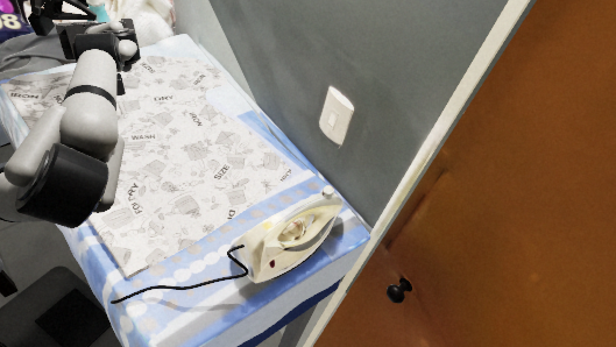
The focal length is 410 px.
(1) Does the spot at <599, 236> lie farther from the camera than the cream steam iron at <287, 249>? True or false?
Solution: False.
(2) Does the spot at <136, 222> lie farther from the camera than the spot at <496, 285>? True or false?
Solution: True.
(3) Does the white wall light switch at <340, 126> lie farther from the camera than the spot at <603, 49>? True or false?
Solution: True.
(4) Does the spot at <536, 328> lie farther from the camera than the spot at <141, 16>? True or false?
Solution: False.
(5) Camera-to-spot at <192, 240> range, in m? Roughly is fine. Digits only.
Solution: 0.83
